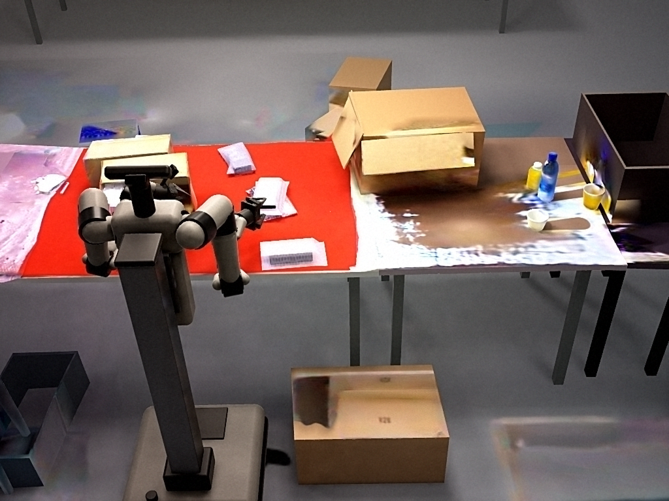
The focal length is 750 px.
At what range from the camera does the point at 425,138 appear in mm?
2880

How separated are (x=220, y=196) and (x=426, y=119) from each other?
1.084 meters

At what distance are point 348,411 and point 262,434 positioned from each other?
13.77 inches

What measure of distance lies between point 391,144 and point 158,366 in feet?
4.016

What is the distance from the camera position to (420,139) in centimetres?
287.9

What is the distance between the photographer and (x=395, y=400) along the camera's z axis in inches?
111.11

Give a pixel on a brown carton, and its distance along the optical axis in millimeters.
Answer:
[361, 447], 2719 millimeters

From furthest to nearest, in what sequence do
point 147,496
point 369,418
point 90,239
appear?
point 369,418 > point 147,496 > point 90,239

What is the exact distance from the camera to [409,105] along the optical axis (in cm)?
306.9

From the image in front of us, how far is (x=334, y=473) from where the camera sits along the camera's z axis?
9.242 ft

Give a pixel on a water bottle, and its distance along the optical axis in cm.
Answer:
(546, 190), 295.0 cm

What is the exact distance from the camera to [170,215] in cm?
211.0

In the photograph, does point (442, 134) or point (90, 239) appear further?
point (442, 134)

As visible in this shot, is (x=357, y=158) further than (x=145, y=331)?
Yes

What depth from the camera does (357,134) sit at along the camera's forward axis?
2948 millimetres

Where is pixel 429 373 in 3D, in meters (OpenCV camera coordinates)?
(0.369, 0.478, 2.923)

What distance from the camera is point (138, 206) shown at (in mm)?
2079

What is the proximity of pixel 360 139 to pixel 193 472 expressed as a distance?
136.4 cm

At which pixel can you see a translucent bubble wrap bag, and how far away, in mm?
[278, 251], 2702 mm

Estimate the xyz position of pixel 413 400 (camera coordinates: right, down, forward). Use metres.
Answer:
(0.295, 0.561, 2.820)
